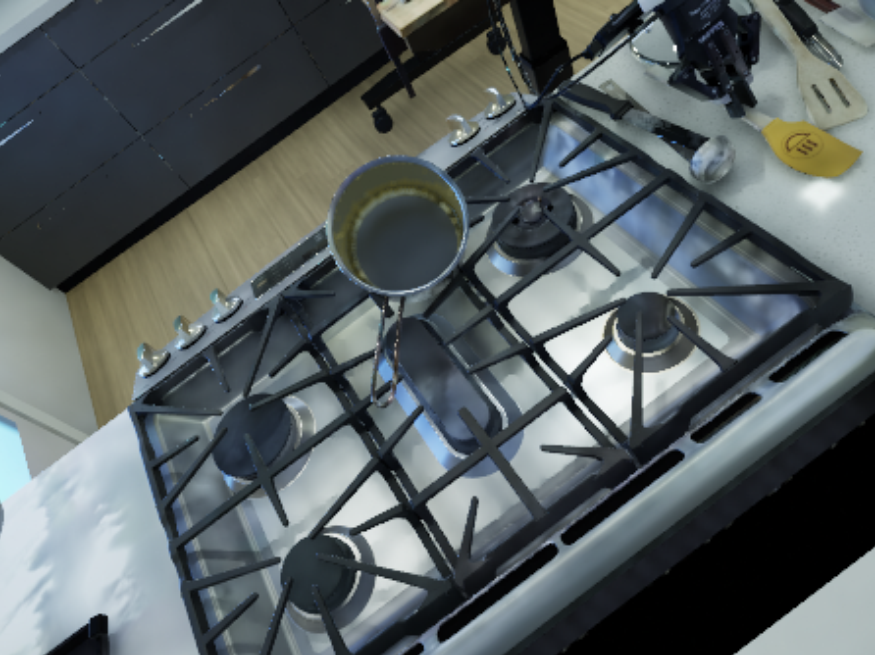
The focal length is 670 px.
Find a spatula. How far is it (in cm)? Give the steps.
Pixel: (805, 155)
Endpoints: (745, 115), (846, 170)
Apparent size = sqrt((846 - 745)^2 + (170 - 115)^2) = 115 px
Physical size ≈ 14.0 cm
Distance = focal length * physical size / apparent size = 670 * 14.0 / 115 = 81.6 cm
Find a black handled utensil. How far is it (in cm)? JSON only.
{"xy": [671, 134], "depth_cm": 88.9}
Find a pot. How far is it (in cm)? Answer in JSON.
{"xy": [381, 242], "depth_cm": 89.1}
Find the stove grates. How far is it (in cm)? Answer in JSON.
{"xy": [673, 428], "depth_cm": 65.9}
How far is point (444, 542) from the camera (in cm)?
70.4
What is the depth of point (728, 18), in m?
0.803
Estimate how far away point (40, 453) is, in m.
1.947
